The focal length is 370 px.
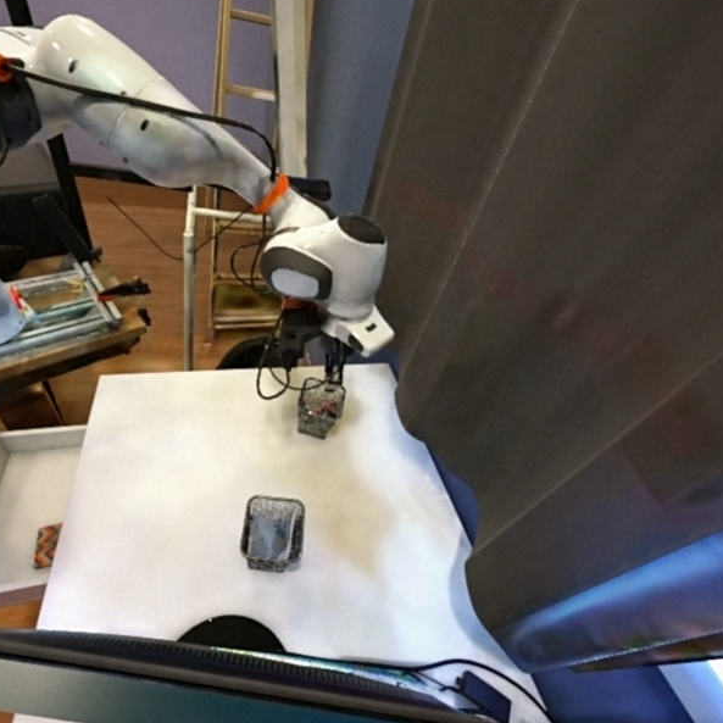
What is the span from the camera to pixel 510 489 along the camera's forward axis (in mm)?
610

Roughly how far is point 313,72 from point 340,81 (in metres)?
0.437

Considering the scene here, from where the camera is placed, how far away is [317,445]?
0.841 m

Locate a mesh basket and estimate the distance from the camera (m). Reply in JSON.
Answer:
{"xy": [315, 433], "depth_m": 0.834}

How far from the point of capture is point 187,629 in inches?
22.04

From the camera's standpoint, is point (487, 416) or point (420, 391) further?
point (420, 391)

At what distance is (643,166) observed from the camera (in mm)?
395

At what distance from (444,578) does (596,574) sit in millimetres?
381

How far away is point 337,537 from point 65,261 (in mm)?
1005

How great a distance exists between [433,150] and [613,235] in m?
0.335

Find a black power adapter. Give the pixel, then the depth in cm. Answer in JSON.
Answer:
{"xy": [483, 699], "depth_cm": 60.9}

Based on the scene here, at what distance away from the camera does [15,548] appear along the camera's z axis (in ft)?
2.165

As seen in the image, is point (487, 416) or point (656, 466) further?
point (487, 416)

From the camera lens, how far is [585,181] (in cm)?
42.7

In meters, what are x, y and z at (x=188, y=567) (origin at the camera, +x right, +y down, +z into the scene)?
(-0.299, 0.349, 0.612)

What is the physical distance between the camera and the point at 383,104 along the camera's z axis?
3.402 feet

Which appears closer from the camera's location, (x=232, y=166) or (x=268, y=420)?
(x=232, y=166)

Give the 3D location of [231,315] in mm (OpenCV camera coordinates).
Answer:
(-784, -278, 2080)

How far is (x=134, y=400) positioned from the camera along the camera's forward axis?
783 mm
